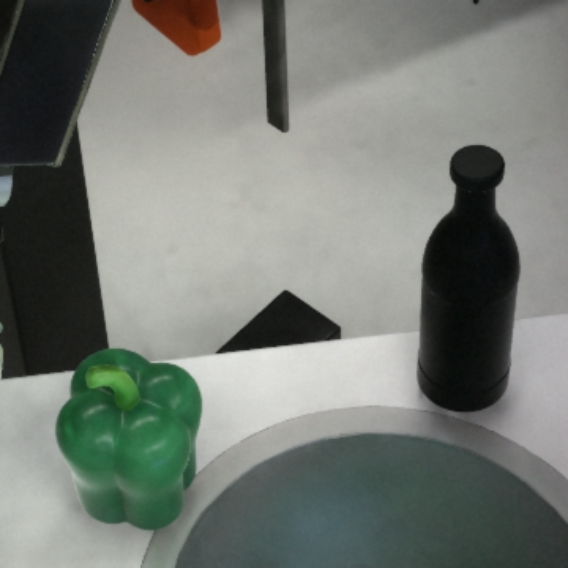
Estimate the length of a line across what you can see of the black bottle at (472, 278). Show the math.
Physical size: about 3.1 cm
Edge pixels: (421, 276), (518, 280)
Size in the image = sqrt((518 - 421)^2 + (280 - 276)^2) = 97 px
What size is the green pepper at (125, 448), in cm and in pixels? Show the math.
Physical size: about 6.0 cm
Edge pixels: (113, 523), (141, 355)
Size in the image = sqrt((141 - 113)^2 + (523 - 355)^2) = 170 px
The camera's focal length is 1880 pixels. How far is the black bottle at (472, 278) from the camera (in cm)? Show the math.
Distance from the camera = focal length * physical size / size in the image = 1880 * 3.1 / 97 = 60.1 cm
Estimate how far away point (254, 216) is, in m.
1.888
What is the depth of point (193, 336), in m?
1.800
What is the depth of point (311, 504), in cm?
67.5
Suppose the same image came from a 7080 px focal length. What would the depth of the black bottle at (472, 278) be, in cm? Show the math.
Distance from the camera = focal length * physical size / size in the image = 7080 * 3.1 / 97 = 226.3 cm
